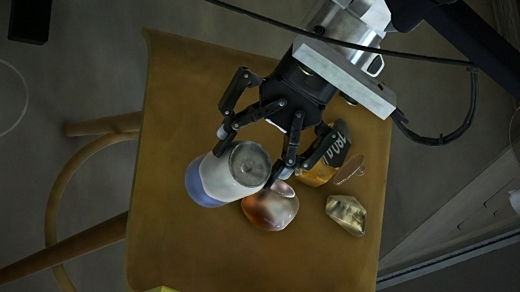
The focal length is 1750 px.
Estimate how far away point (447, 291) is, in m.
2.558
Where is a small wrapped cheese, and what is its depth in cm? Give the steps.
Pixel: (340, 213)
Opposite edges: (329, 196), (365, 226)
Size in the image = sqrt((365 - 329)^2 + (226 - 196)^2) = 47 px
Real size: about 6.3 cm
Depth = focal length * real size / size in the image = 1750 * 6.3 / 47 = 234.6 cm
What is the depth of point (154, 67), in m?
2.196
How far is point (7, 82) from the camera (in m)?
2.747
